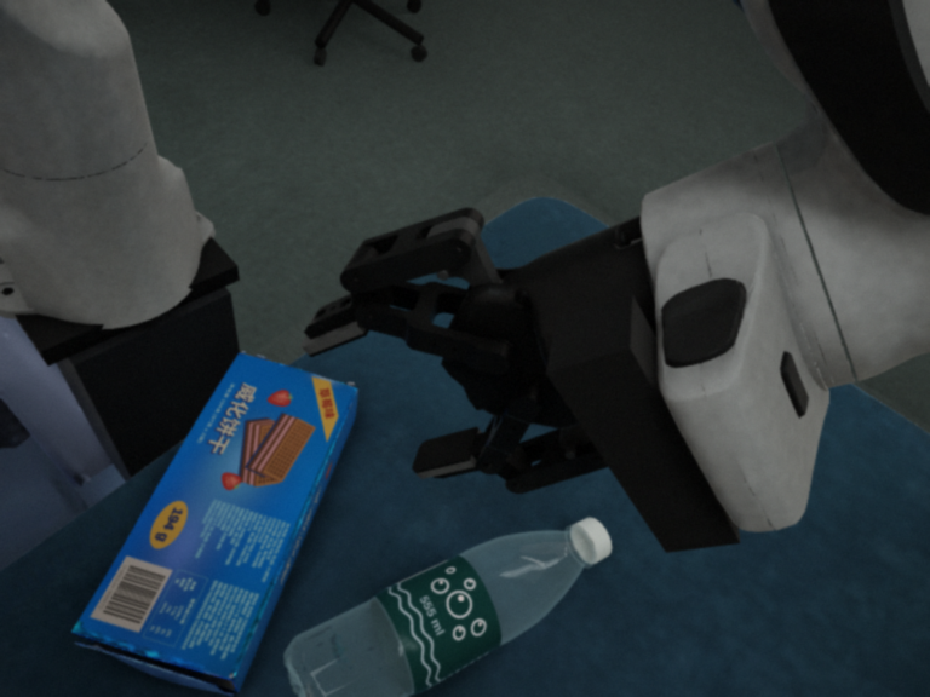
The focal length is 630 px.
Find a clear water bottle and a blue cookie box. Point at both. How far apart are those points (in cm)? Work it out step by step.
Clear water bottle: pixel (339, 650), depth: about 36.5 cm
Blue cookie box: pixel (250, 537), depth: about 40.7 cm
Gap across the image: about 8.4 cm
Depth gap = 40.7 - 36.5 = 4.2 cm
Total distance = sqrt(gap across the image^2 + depth gap^2) = sqrt(8.4^2 + 4.2^2) = 9.4 cm
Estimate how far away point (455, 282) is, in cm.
64.4
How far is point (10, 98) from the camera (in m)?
0.373
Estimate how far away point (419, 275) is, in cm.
24.9
